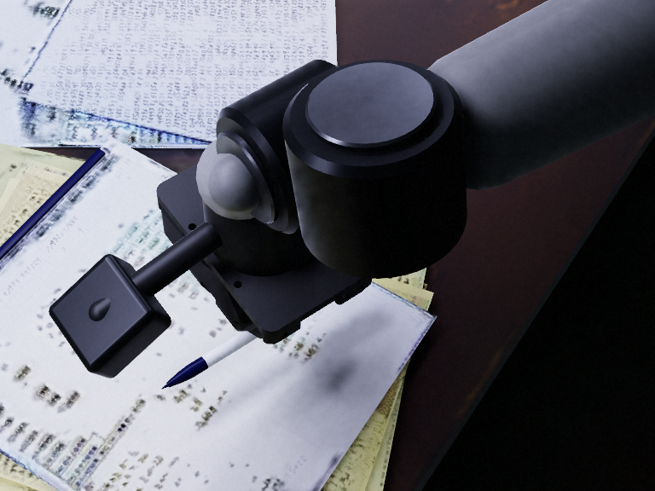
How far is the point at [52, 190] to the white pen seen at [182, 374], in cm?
about 17.9 centimeters
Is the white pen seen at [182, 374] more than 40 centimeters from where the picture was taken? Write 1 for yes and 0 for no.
1
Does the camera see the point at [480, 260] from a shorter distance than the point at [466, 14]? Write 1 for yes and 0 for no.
1
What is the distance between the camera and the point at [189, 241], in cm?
about 55.7 centimeters
